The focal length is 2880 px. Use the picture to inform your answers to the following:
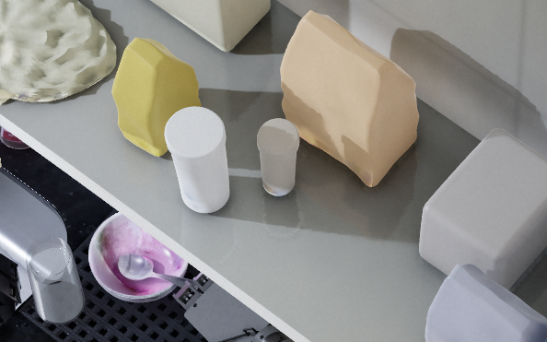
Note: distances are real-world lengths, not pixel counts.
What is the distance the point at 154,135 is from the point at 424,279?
12.75 inches

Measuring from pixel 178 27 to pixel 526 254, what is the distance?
484mm

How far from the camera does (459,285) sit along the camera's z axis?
9.371ft

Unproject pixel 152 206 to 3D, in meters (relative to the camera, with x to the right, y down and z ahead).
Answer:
(-0.129, 0.038, 3.069)

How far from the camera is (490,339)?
2.86 m

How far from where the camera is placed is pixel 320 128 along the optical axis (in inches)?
119.88

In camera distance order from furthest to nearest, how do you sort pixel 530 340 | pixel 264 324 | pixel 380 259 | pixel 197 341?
1. pixel 197 341
2. pixel 264 324
3. pixel 380 259
4. pixel 530 340

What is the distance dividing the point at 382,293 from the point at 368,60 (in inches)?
10.08

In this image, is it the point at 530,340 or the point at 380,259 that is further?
the point at 380,259

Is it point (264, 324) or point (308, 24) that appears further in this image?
point (264, 324)

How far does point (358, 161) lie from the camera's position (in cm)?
304.1

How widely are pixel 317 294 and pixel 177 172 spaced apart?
7.64 inches

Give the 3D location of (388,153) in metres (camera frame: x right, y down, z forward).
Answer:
(0.121, -0.018, 3.038)

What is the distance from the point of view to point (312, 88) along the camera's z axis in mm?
2986

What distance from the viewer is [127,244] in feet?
11.91

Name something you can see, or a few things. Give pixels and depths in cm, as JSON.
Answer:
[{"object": "light orange packet", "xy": [333, 81], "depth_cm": 296.4}, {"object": "grey box", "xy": [523, 192], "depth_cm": 293.7}, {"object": "translucent grey cup", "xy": [280, 158], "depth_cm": 298.5}]

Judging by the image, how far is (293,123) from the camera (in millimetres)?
2997

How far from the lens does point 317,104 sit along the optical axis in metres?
3.00
